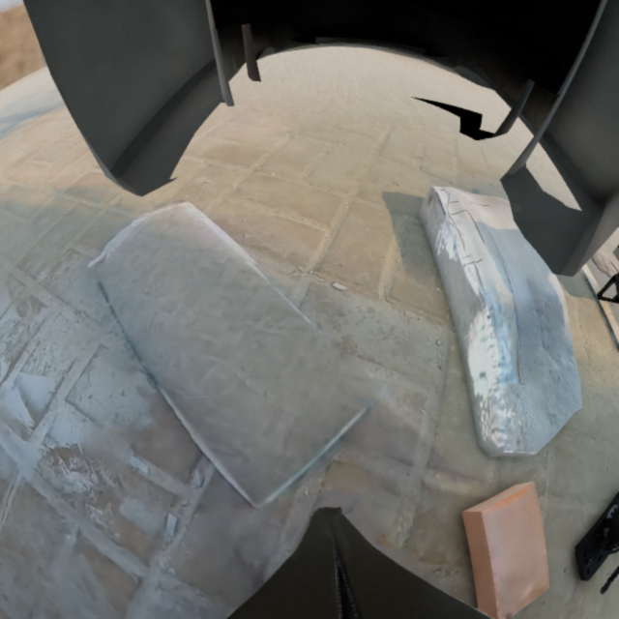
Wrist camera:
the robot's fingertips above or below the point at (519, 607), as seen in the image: Above
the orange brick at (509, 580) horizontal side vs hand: Right
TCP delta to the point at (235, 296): Left 10.3 cm, up 7.4 cm, forward 31.9 cm
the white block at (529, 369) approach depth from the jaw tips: 24.7 cm
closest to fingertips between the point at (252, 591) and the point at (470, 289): The point at (252, 591)
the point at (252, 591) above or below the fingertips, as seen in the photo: Below
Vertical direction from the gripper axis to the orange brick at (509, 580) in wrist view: Down
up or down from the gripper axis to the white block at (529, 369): Down
